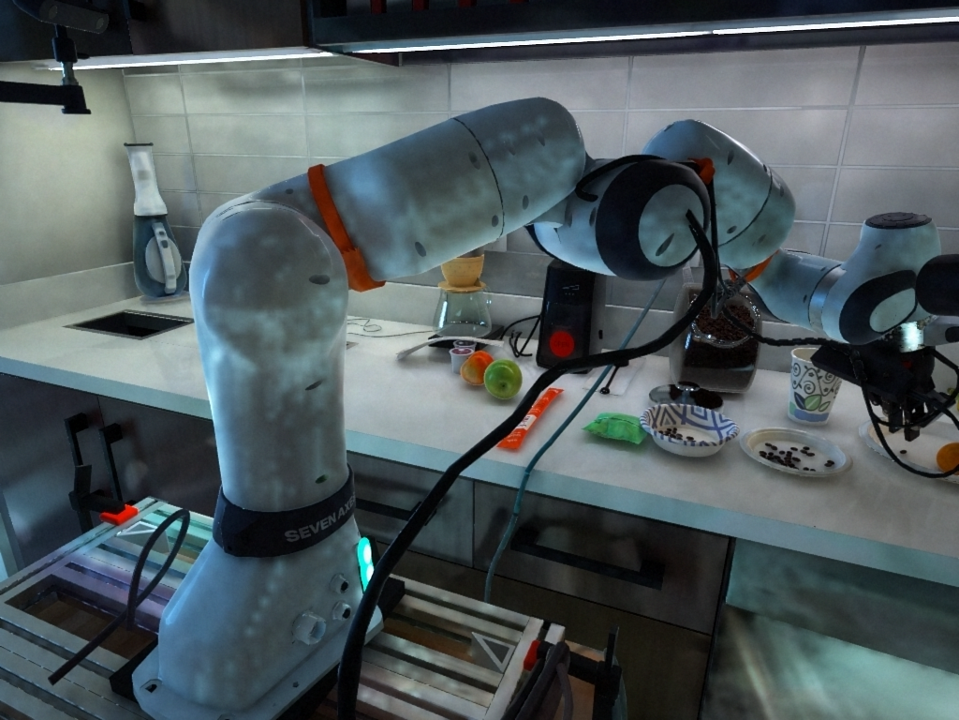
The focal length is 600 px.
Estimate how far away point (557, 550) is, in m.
0.88
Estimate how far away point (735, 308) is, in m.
1.22
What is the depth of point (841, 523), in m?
0.75
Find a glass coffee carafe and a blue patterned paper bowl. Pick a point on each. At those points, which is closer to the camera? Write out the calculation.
Glass coffee carafe: pixel (449, 317), depth ≈ 134.7 cm
Blue patterned paper bowl: pixel (660, 418), depth ≈ 99.1 cm
Compare the depths: 99.1 < 134.7
Closer: blue patterned paper bowl
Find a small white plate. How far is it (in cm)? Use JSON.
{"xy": [787, 440], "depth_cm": 96.0}
